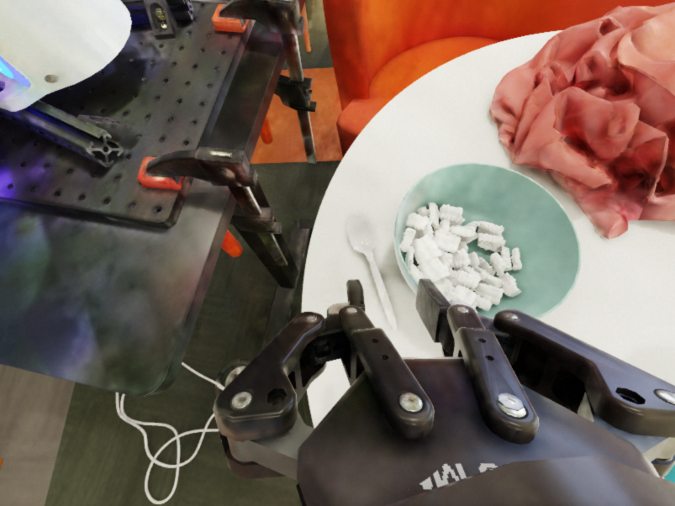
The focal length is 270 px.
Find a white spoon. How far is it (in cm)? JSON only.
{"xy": [363, 231], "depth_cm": 33.4}
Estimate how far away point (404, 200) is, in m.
0.274
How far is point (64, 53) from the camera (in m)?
0.233
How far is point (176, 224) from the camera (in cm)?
25.6
